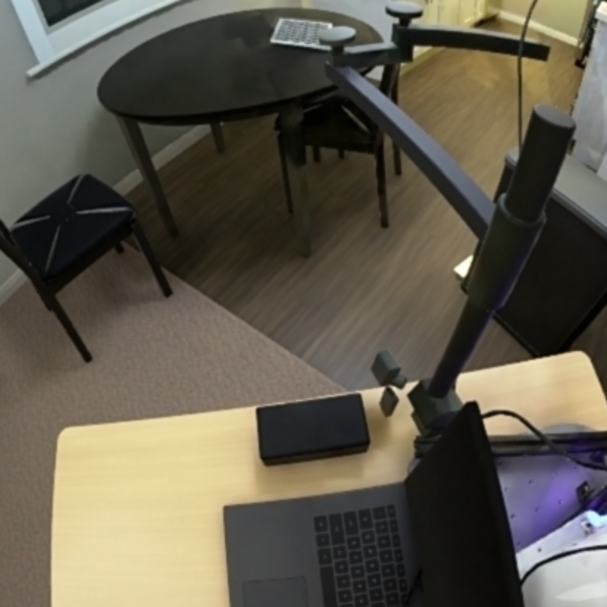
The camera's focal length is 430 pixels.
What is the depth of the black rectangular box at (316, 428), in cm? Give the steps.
Actual span ≈ 14.5 cm
Endpoints: (257, 437), (367, 422)
Apparent span = √((367 − 257)² + (437 − 422)²) = 111 px
Distance from the camera = focal length × actual span / apparent span = 430 × 14.5 / 111 = 56.2 cm
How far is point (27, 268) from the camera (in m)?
1.141
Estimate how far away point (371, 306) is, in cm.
155.5
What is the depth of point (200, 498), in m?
0.562
